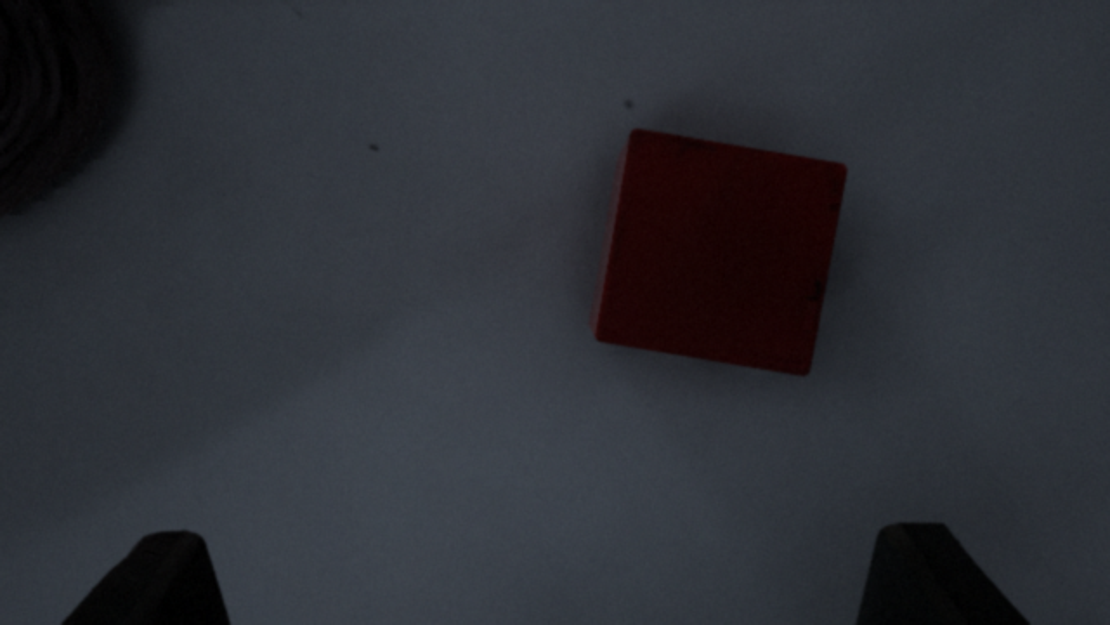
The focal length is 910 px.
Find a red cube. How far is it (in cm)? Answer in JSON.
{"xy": [720, 280], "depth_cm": 20.5}
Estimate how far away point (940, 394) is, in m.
0.255
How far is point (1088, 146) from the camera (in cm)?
25.2
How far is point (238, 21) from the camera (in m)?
0.252
